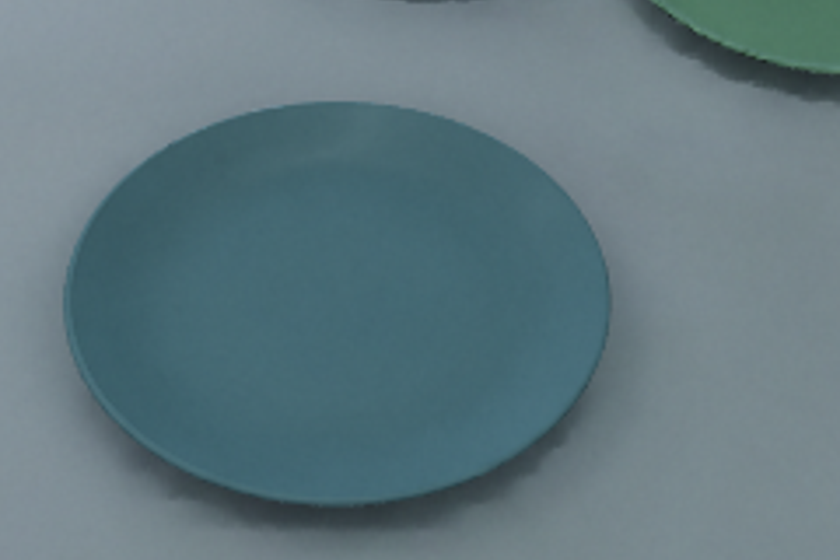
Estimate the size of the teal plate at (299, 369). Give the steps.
True span ≈ 18.1 cm
Edge pixels: (63, 304), (612, 304)
Span in pixels = 612 - 63 = 549 px
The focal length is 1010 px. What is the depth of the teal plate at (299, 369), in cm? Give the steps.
Depth = focal length * true span / span in pixels = 1010 * 18.1 / 549 = 33.3 cm
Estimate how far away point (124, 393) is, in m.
0.303
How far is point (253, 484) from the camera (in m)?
0.285
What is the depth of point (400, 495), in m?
0.290
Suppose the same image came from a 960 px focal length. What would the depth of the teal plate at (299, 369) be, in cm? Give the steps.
Depth = focal length * true span / span in pixels = 960 * 18.1 / 549 = 31.7 cm
